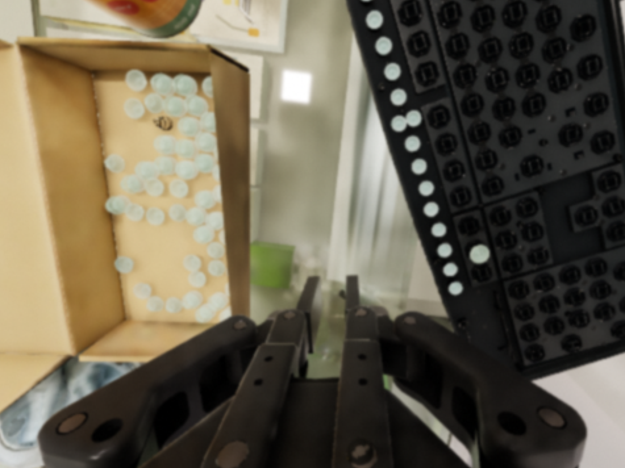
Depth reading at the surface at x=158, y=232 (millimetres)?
234 mm.
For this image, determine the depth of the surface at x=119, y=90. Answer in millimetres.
207 mm.
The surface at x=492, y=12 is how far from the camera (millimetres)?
147 mm.
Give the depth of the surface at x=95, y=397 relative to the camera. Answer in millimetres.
88 mm.
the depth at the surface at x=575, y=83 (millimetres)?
150 mm.
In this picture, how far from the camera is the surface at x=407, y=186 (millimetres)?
187 mm.
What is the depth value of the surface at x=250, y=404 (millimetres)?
73 mm.
